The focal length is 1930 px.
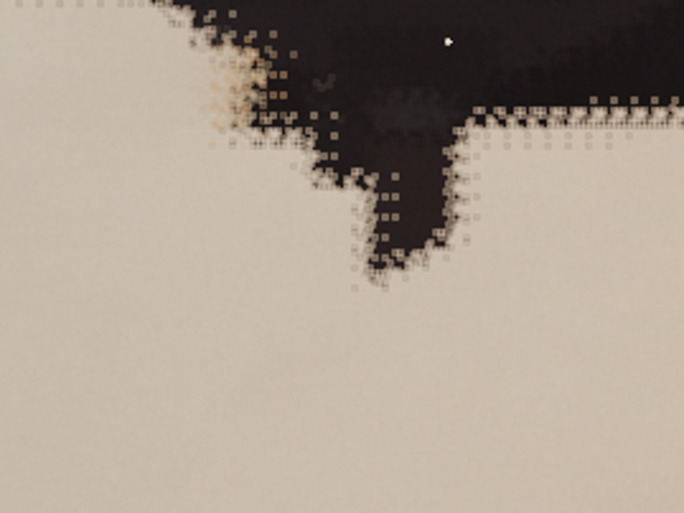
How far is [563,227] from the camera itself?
5.5 cm

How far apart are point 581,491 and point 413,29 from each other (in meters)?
0.02

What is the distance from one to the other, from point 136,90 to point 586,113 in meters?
0.01

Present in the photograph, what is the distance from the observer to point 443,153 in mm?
54

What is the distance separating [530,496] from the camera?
60mm

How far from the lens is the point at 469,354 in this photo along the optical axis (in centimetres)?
5.7

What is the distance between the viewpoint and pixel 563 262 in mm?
55

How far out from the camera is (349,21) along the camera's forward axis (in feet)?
0.17

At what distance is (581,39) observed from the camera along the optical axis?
0.05 metres

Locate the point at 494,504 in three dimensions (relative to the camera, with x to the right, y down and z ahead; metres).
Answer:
(0.005, 0.008, 0.060)

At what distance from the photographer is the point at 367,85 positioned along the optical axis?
53mm

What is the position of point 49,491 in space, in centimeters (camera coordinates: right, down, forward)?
(-0.9, 0.7, 6.0)

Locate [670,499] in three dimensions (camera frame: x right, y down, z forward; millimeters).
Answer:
(10, 7, 60)

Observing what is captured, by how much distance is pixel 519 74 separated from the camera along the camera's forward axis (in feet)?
0.17
